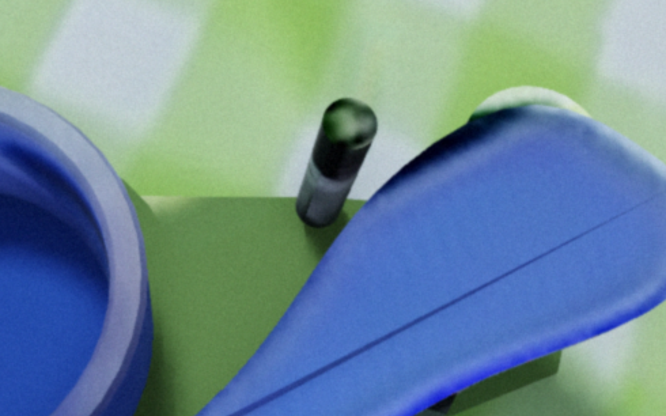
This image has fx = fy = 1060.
Distance of the surface at (347, 356) from the lens? about 0.150 m
Distance of the surface at (504, 186) relative to the surface at (245, 397)? about 0.050 m
Find the depth of the surface at (129, 287). about 0.169 m
Depth to the surface at (522, 254), please. about 0.158 m
Guess how far the surface at (69, 150) is from the lens. about 0.175 m
Could you work out the distance between the surface at (129, 287) and the surface at (242, 394)? about 0.033 m
What's the depth to the surface at (504, 186)? about 0.161 m
